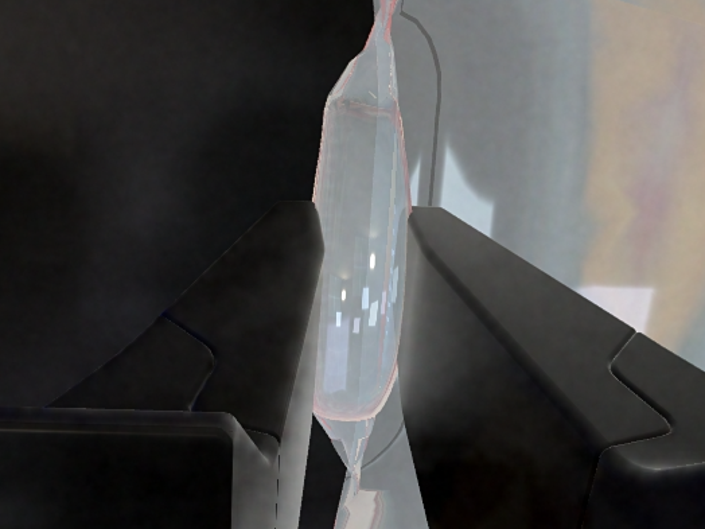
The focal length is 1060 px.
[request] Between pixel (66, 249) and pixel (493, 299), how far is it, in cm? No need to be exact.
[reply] 6 cm.
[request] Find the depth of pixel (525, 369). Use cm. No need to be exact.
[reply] 7 cm.
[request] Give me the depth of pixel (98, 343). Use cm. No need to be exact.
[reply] 13 cm.
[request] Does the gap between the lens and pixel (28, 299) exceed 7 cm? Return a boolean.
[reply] True
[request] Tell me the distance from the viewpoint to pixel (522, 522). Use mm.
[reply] 73 mm.
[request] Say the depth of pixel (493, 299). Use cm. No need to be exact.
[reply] 8 cm.
